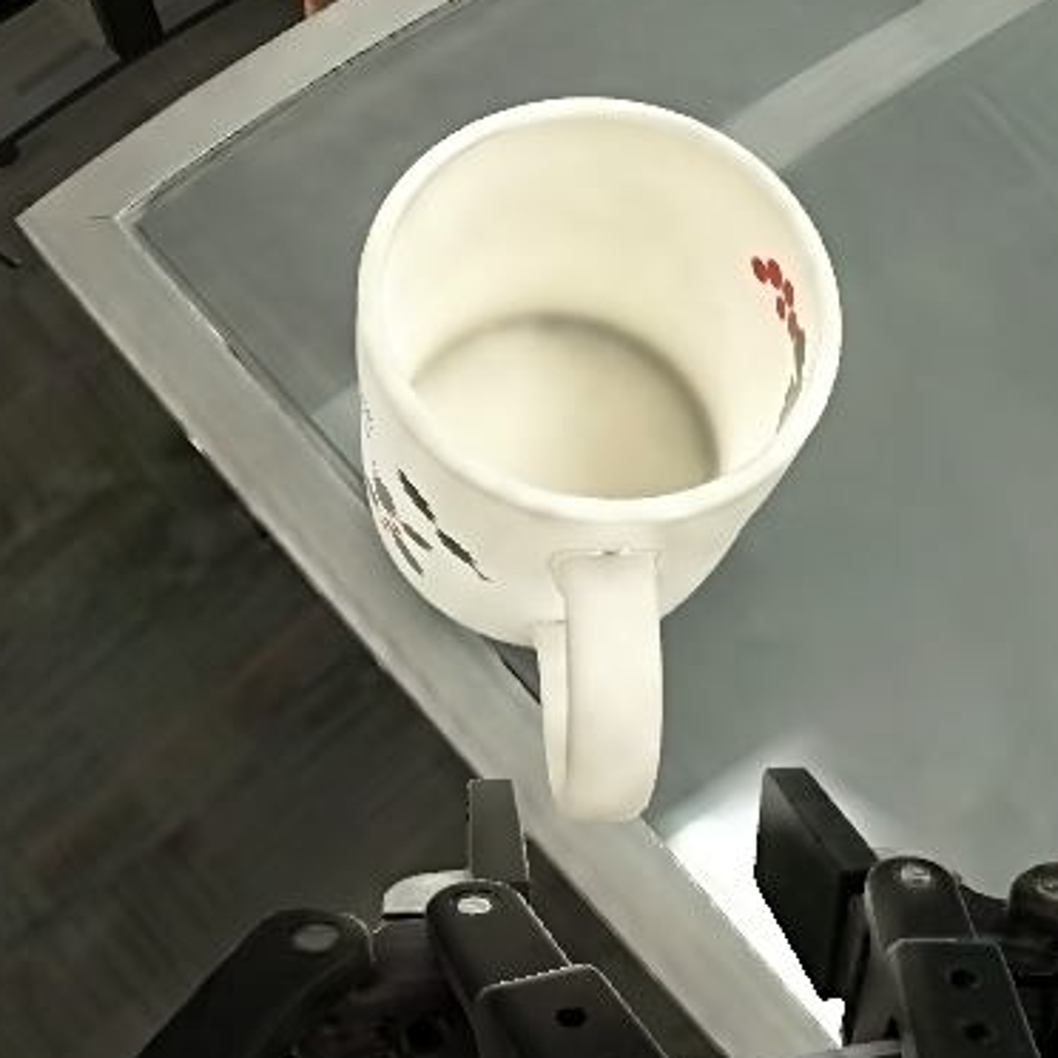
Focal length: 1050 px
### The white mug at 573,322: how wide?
7.6 centimetres

